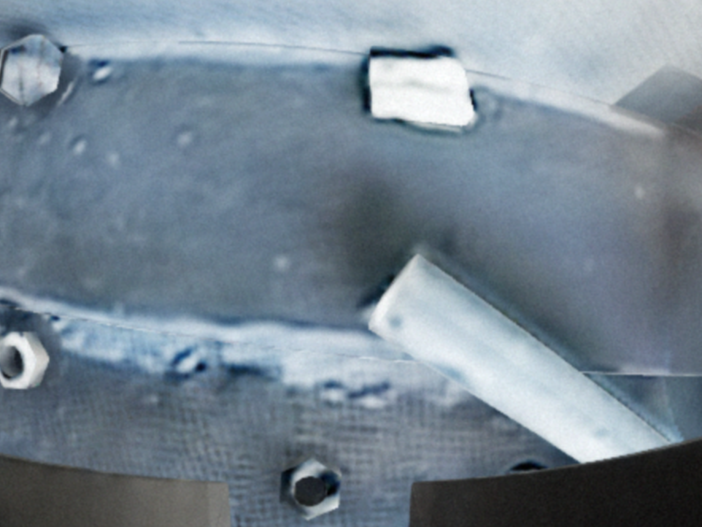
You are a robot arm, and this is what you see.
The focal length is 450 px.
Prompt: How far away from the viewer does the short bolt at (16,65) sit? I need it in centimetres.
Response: Depth: 8.0cm.

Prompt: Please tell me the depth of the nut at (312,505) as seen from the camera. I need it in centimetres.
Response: Depth: 8.8cm.

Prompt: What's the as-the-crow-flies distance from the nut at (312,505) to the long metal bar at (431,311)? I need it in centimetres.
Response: It's about 5.1cm.

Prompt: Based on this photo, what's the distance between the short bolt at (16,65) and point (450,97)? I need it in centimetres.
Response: approx 10.5cm

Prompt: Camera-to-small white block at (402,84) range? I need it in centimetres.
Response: 9.8cm from the camera.

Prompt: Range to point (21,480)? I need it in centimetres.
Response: The camera is 2.1cm from point (21,480).

